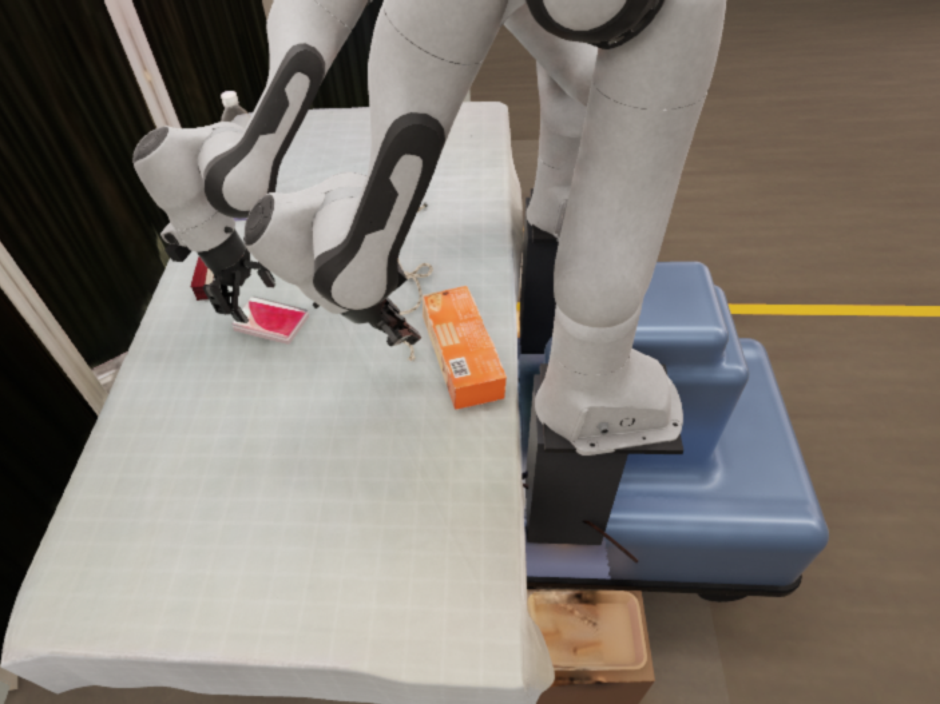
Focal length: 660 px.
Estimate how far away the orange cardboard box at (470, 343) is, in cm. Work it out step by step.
Actual size ≈ 9.8 cm
Edge pixels: (436, 356), (490, 337)
Apparent size = sqrt((490 - 436)^2 + (356 - 337)^2) = 57 px
Depth = focal length * actual size / apparent size = 660 * 9.8 / 57 = 113.5 cm
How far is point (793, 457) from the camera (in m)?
1.368
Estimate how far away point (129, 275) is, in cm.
201.3
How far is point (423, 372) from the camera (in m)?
1.132
